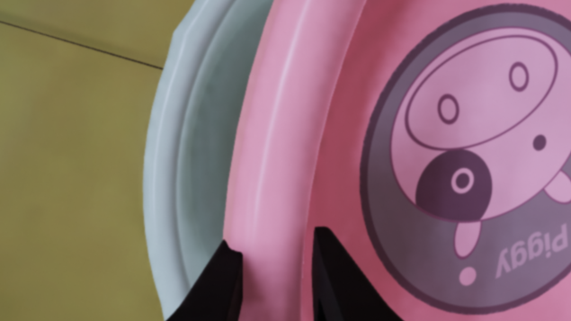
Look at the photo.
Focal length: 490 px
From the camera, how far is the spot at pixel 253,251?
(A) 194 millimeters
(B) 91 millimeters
B
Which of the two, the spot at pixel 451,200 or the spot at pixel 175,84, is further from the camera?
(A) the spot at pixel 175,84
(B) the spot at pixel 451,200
B
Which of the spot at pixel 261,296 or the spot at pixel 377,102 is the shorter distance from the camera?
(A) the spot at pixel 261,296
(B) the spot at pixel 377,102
A
